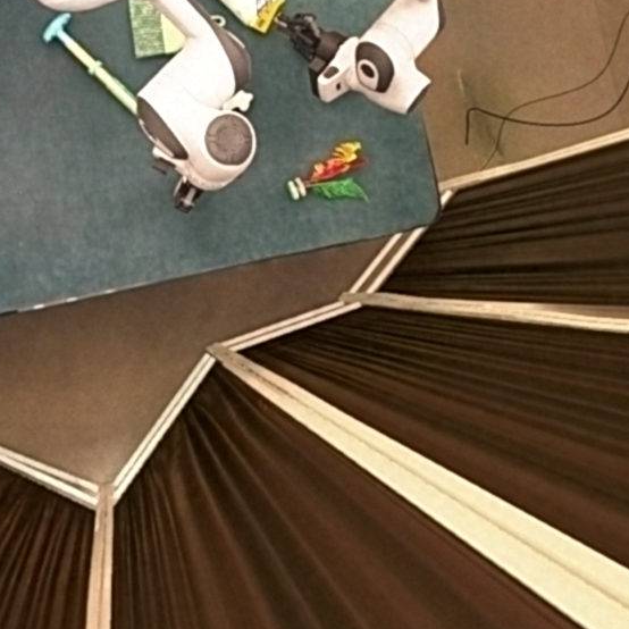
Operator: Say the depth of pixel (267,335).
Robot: 1.889 metres
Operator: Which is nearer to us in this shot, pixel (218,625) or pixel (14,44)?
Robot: Pixel (218,625)
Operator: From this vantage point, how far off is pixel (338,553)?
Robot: 0.695 metres
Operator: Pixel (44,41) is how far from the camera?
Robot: 1.157 metres
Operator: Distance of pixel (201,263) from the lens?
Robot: 1.293 metres
